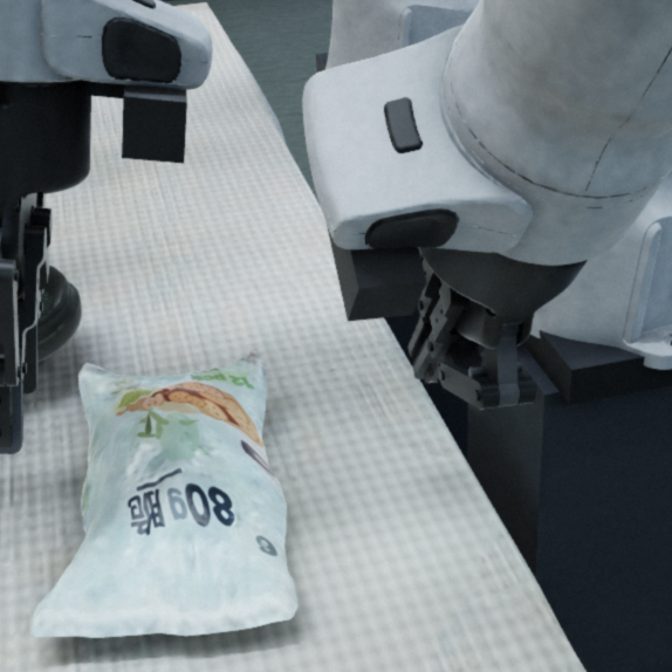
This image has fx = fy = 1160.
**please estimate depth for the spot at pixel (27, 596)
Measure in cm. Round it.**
57 centimetres

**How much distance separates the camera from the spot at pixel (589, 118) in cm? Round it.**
35 centimetres

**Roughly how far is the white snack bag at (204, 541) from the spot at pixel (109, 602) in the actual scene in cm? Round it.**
5 centimetres

